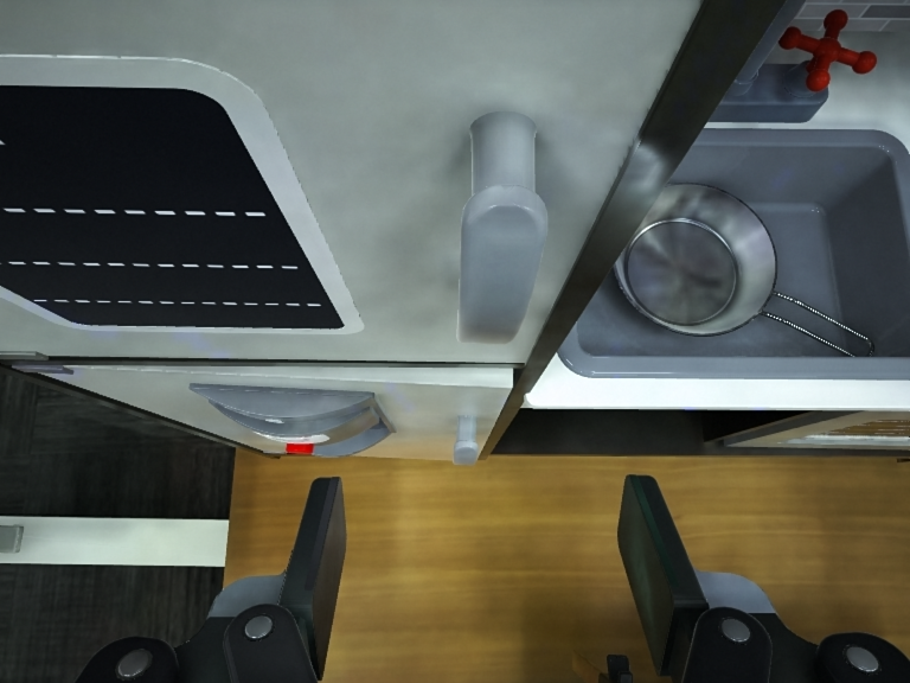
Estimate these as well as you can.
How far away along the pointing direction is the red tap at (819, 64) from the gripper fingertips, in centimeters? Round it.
Roughly 32 centimeters ahead of the tips.
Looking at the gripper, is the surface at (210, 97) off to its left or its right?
That's left.
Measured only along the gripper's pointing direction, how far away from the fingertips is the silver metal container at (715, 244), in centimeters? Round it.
About 37 centimeters, forward only.
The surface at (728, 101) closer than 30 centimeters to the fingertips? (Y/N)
N
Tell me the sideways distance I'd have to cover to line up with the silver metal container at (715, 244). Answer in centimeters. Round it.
It comes to 20 centimeters to the right.
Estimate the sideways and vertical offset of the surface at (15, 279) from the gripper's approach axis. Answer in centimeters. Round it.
Go 16 centimeters to the left and 2 centimeters up.
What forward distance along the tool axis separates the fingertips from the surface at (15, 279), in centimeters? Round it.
Still 9 centimeters.
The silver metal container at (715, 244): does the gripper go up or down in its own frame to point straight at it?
Move down.
